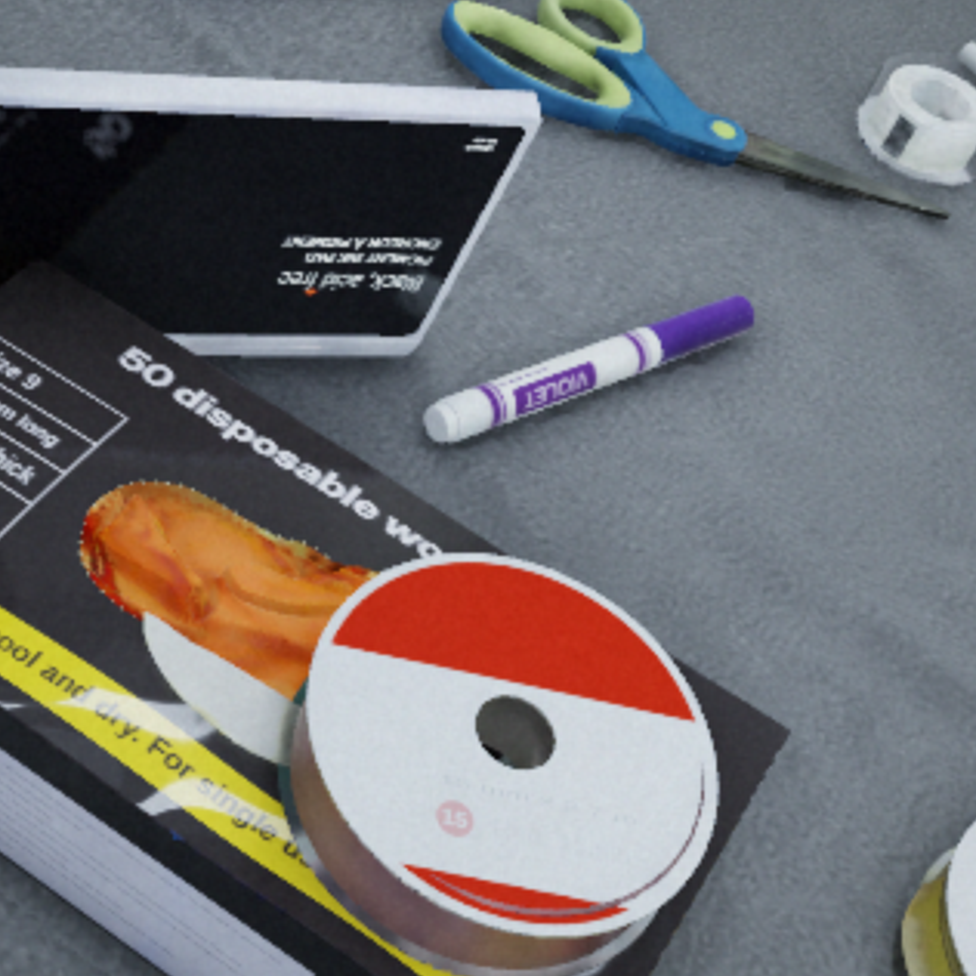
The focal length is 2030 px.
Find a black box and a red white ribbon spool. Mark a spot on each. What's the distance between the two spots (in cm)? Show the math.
Black box: at (54, 576), depth ≈ 49.7 cm
Red white ribbon spool: at (634, 752), depth ≈ 46.5 cm
Gap across the image ≈ 14.1 cm
Depth gap = 49.7 − 46.5 = 3.2 cm
Total distance = √(gap across the image² + depth gap²) = √(14.1² + 3.2²) = 14.5 cm
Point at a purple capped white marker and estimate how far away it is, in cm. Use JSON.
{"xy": [634, 344], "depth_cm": 67.0}
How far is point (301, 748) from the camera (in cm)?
46.4
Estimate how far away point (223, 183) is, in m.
0.556
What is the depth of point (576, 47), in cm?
78.2
